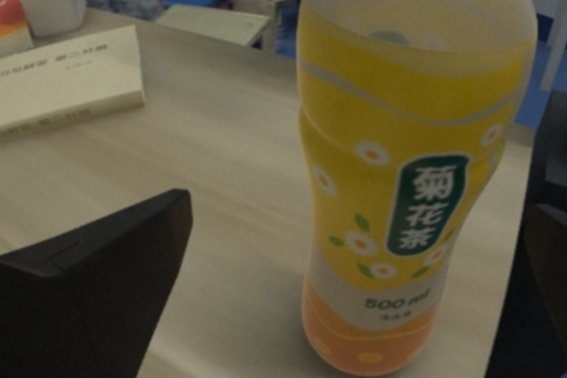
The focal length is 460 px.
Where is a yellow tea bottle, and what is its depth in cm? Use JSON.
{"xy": [420, 53], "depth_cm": 9.1}
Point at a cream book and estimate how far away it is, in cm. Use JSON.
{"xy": [112, 79], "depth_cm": 35.6}
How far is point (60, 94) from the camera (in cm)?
33.5
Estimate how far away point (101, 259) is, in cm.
6.8
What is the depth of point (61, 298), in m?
0.056
